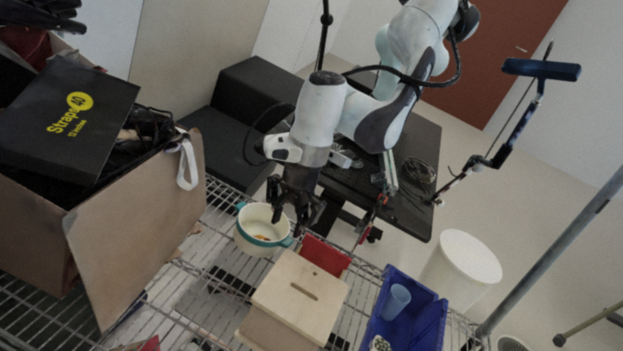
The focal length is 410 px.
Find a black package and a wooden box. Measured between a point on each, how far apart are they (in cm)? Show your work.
Black package: at (59, 126), depth ≈ 64.6 cm
Wooden box: at (277, 312), depth ≈ 69.4 cm
Offset in the image plane ≈ 46.6 cm
Depth offset = 69.4 - 64.6 = 4.8 cm
Distance = sqrt(offset in the image plane^2 + depth offset^2) = sqrt(46.6^2 + 4.8^2) = 46.8 cm
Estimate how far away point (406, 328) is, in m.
0.917
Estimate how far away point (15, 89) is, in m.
0.774
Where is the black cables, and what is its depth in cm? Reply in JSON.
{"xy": [139, 158], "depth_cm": 73.8}
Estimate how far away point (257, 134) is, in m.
2.332
